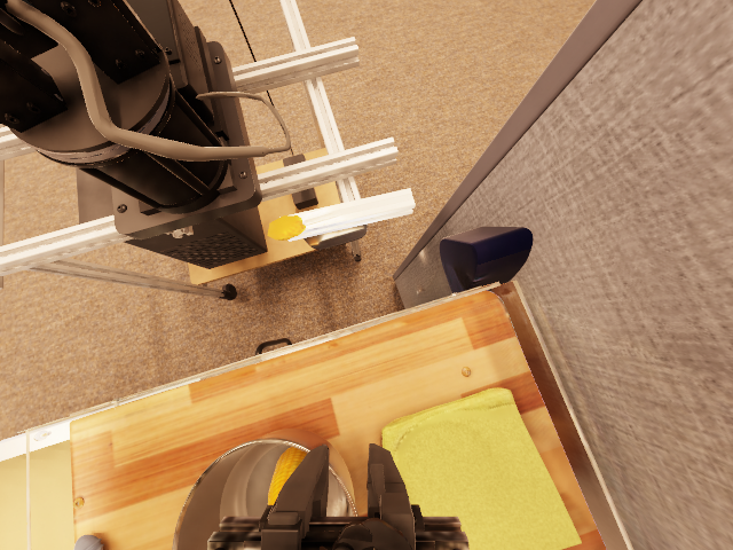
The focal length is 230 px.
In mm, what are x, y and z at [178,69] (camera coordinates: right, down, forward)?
(-152, -166, 185)

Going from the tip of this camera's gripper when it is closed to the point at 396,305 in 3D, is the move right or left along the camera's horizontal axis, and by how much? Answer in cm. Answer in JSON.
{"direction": "right", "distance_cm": 10.7}

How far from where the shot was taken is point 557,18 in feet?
3.125

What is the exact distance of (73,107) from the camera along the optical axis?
136 mm

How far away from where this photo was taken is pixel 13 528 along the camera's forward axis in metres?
0.264

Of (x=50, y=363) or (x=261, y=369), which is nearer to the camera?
(x=261, y=369)

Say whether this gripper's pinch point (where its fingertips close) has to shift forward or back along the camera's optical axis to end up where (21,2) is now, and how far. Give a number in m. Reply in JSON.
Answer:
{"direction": "back", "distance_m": 0.030}

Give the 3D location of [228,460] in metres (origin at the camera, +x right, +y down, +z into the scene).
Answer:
(-0.094, 0.126, 0.157)

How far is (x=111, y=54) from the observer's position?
128mm

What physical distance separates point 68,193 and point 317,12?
121.3 cm

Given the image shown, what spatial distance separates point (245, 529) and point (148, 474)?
171mm

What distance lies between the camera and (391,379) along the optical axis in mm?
198

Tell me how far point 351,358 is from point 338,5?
1.466 meters

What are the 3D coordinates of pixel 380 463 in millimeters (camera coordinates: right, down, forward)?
(7, 97, 118)

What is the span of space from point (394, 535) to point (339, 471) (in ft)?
0.296

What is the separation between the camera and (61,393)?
0.698 m

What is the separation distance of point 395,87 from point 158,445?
1.162 meters

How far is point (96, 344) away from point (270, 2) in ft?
4.895

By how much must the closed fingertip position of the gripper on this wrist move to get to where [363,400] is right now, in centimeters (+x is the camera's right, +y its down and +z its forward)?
(0.8, -0.4, 6.3)

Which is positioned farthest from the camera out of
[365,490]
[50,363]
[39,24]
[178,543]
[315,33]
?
[315,33]

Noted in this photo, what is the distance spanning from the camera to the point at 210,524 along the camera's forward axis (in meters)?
0.159

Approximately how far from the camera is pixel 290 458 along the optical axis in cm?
17.4

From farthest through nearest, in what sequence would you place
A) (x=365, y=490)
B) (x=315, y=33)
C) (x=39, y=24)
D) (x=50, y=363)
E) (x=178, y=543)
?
(x=315, y=33)
(x=50, y=363)
(x=365, y=490)
(x=178, y=543)
(x=39, y=24)

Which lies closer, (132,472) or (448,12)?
(132,472)

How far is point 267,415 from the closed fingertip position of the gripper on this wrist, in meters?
0.097

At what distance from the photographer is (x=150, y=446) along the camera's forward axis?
0.627ft

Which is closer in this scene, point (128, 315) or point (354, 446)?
point (354, 446)
